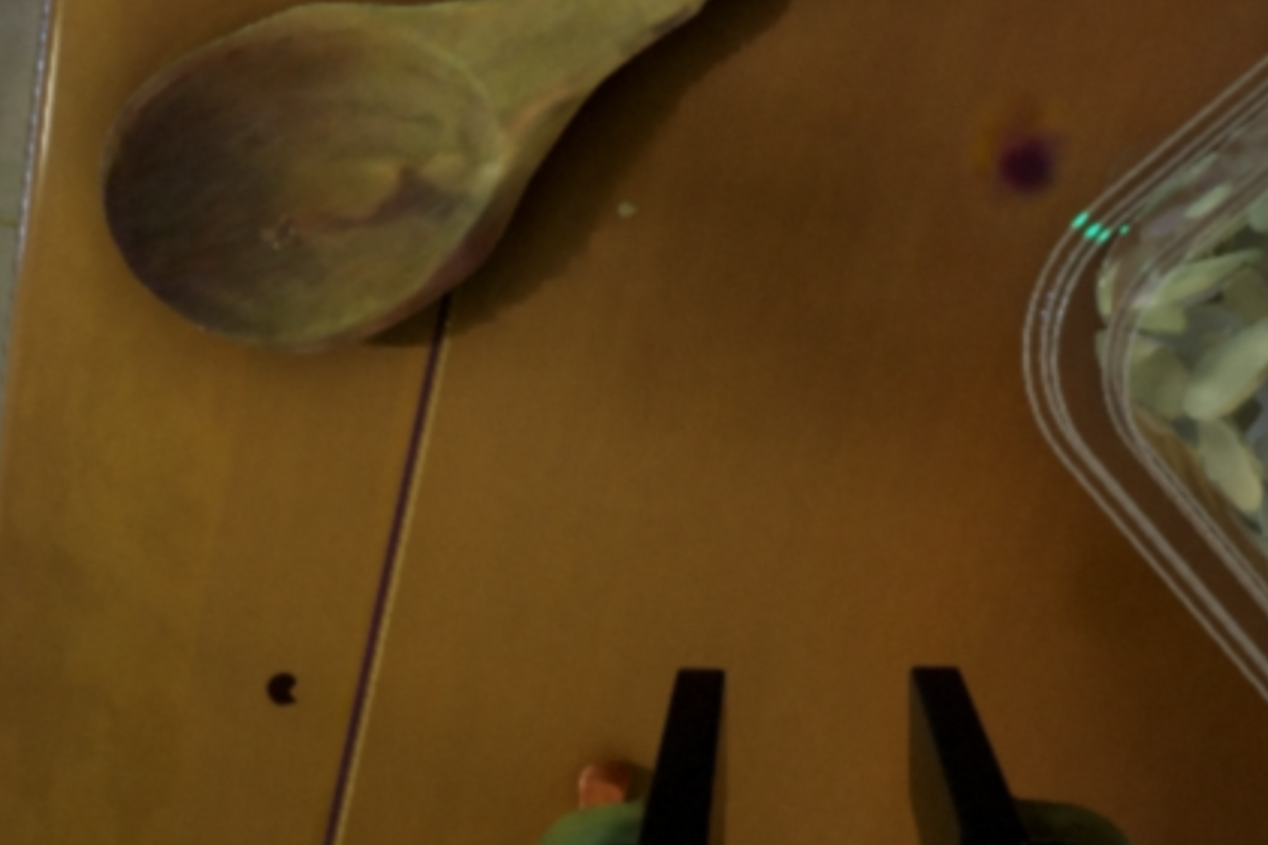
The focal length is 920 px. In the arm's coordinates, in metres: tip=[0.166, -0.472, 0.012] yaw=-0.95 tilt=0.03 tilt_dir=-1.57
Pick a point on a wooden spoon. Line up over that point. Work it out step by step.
Wooden spoon: pixel (291, 164)
Spot straight below the gripper: (794, 528)
Error right in the image ~ -0.094 m
Error up in the image ~ 0.077 m
Image right, in the arm's axes = (cos(yaw), sin(yaw)) = (cos(-0.95), sin(-0.95)) = (0.582, -0.813)
Image up, in the arm's axes = (-sin(yaw), cos(yaw)) = (0.813, 0.582)
Move = error right * image right + error up * image up = -0.094 * (0.582, -0.813) + 0.077 * (0.813, 0.582) = (0.008, 0.121) m
Target = tip + move = (0.166, -0.472) + (0.008, 0.121) = (0.174, -0.351) m
Distance to move = sqrt(0.008**2 + 0.121**2) = 0.121 m
Lined up to begin with (within 0.02 m)? 0.121 >= 0.02, so no
